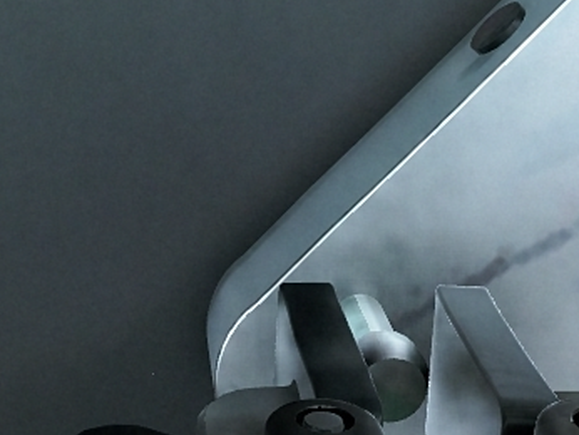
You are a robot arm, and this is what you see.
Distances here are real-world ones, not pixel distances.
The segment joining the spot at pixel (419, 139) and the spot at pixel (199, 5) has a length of four centimetres.
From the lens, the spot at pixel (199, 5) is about nineteen centimetres away.
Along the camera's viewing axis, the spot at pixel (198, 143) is twenty centimetres out.
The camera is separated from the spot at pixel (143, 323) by twenty-one centimetres.
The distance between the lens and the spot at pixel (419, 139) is eighteen centimetres.
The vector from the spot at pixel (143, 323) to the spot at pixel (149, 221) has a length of two centimetres.
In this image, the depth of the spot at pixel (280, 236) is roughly twenty centimetres.
